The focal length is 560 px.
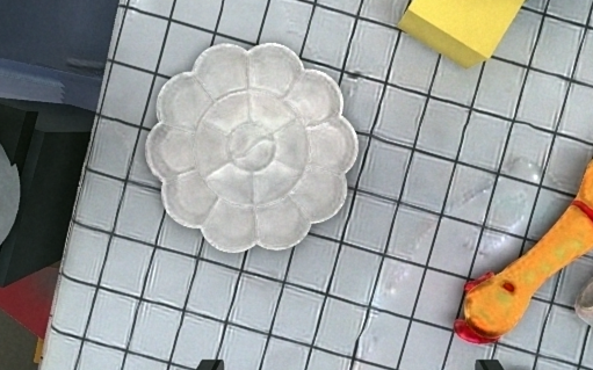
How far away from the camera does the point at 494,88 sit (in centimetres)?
46.3

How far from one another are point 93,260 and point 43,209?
0.268ft

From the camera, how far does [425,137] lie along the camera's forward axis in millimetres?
471

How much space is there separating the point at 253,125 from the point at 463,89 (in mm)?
182

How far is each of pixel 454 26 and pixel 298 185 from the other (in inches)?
7.04

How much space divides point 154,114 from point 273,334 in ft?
0.71

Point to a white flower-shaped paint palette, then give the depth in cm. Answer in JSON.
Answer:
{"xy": [210, 144], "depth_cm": 47.6}

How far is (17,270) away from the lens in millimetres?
527

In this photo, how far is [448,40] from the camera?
16.02 inches

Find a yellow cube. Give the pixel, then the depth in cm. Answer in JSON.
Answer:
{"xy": [468, 40], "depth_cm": 39.2}

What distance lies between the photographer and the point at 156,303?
1.640 ft

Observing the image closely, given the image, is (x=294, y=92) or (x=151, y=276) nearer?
(x=294, y=92)

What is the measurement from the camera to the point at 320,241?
48.6cm

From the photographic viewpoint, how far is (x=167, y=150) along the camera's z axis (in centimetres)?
48.0

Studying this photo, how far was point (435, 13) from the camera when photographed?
1.285ft

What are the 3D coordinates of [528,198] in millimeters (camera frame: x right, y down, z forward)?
(202, 12, 471)

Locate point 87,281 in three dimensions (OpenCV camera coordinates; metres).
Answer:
(-0.178, 0.082, 0.502)

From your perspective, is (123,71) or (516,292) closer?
(516,292)
